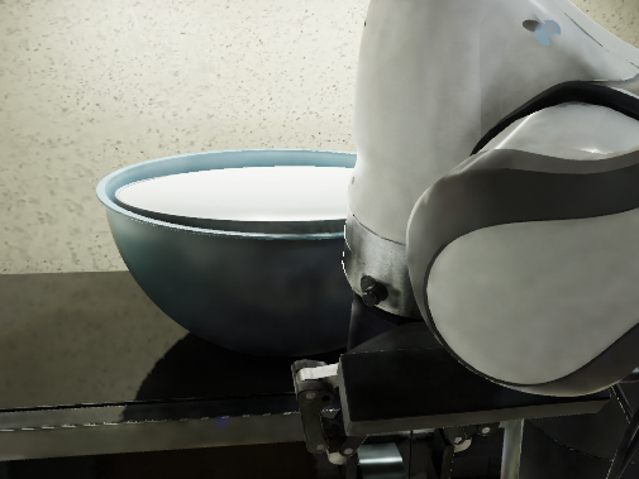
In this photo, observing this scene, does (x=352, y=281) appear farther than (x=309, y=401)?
No

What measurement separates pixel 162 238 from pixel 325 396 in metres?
0.169

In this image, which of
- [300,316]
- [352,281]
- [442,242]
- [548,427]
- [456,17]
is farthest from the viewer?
[548,427]

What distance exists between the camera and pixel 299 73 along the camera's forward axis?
0.947 meters

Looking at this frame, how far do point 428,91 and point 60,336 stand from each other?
461 mm

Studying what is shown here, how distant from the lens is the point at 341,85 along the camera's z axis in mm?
957

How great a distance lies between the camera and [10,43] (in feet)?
2.934

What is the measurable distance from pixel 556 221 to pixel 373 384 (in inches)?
6.33

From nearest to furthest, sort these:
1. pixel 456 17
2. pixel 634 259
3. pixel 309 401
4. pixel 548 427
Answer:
pixel 634 259 < pixel 456 17 < pixel 309 401 < pixel 548 427

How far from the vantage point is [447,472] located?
1.993ft

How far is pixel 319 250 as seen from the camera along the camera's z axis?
0.611 metres

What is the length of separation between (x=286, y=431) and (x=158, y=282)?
14.1 centimetres

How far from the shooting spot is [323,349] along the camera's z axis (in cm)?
69.4

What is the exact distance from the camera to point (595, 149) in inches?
13.06

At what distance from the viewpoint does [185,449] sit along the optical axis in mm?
623

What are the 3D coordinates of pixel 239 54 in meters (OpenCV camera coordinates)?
(-0.081, -0.188, 0.932)

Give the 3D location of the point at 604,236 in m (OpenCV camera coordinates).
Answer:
(0.094, -0.001, 0.300)

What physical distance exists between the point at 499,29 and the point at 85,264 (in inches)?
26.63

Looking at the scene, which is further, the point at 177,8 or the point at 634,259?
the point at 177,8

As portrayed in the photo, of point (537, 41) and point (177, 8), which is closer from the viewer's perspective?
point (537, 41)

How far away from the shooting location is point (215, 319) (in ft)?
2.151

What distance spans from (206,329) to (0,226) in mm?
372

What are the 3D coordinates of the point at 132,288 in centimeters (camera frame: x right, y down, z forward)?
(-17.6, 4.7, 86.3)
